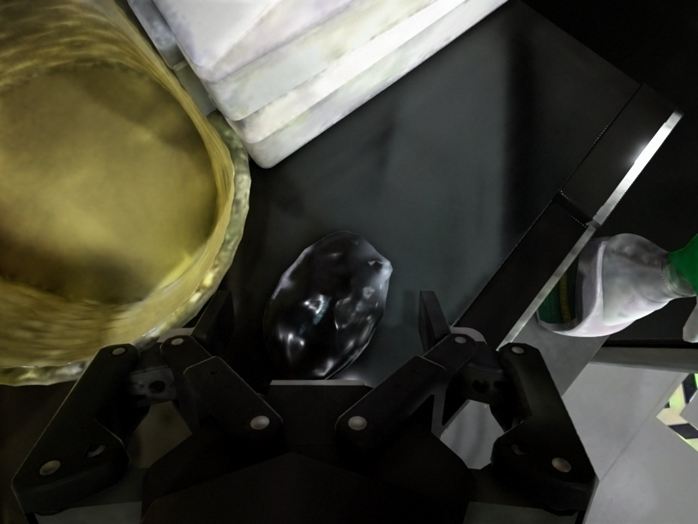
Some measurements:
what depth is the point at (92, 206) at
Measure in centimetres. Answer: Somewhere near 25.3 cm.
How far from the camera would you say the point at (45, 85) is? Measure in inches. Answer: It's 10.5 in away.
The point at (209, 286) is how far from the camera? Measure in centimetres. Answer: The camera is 18.4 cm from the point at (209, 286).
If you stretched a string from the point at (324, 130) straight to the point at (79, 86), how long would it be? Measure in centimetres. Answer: Roughly 15.2 cm.
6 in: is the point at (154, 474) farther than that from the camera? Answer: no
